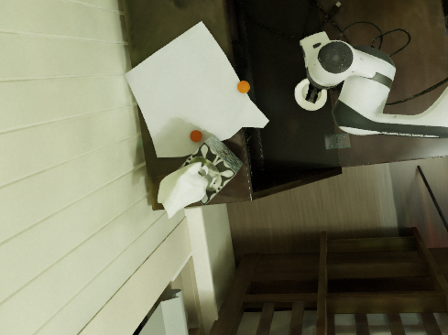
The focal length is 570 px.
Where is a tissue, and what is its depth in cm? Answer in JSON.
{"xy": [178, 197], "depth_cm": 131.0}
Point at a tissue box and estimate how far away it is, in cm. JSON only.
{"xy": [212, 153], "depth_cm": 134.4}
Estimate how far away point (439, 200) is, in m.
2.380
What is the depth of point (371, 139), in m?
1.651
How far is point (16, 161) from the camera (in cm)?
95.2
